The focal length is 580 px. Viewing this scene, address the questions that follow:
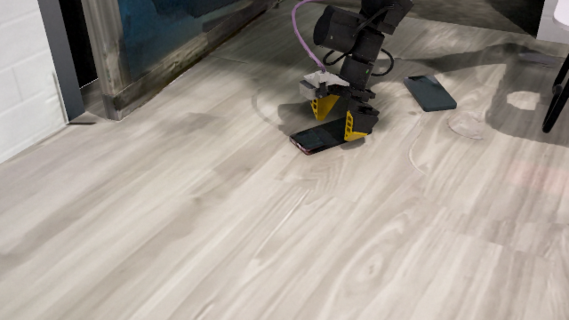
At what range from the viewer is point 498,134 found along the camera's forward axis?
3.729 feet

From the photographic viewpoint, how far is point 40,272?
2.767 ft

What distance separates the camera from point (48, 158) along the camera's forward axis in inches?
43.36

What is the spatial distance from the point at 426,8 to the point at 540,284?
1156 millimetres

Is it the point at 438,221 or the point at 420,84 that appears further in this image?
the point at 420,84

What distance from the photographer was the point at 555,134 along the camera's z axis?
1132 millimetres

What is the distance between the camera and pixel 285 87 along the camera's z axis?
1.33m

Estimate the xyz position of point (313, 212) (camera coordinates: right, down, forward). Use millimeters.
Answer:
(47, 85, 947)

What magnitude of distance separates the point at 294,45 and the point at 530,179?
0.75m

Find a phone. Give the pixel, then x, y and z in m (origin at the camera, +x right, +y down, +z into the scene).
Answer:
(309,146), at (0.048, -0.026, 1.098)

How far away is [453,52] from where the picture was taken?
1.48 meters

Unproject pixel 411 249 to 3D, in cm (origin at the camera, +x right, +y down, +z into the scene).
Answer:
(18.9, 13.3, 86.6)

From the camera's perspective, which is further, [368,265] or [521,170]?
[521,170]

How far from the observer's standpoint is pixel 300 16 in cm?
173.3

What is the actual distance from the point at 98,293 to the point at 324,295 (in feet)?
1.02

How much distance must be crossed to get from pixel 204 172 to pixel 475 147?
0.51 m

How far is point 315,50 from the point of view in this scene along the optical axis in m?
1.51

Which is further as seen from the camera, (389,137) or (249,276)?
(389,137)
